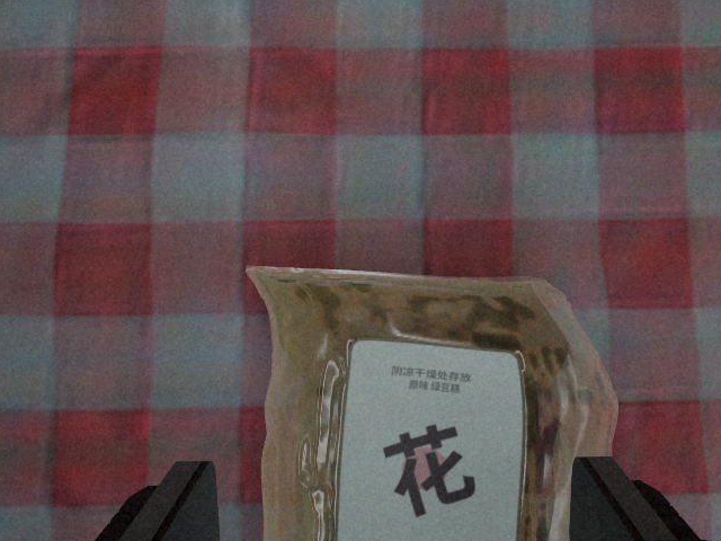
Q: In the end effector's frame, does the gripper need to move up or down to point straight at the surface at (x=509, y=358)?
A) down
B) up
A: B
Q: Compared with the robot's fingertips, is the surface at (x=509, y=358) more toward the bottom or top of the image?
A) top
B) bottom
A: A
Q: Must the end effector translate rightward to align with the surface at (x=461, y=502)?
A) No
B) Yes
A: B
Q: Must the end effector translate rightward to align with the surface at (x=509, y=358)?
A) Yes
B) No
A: A
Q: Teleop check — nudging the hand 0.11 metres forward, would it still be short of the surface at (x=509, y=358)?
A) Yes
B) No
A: B
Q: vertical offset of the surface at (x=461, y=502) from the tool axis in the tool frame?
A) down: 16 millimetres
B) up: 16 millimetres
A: A
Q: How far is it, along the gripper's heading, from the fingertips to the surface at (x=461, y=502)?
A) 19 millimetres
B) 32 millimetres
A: B
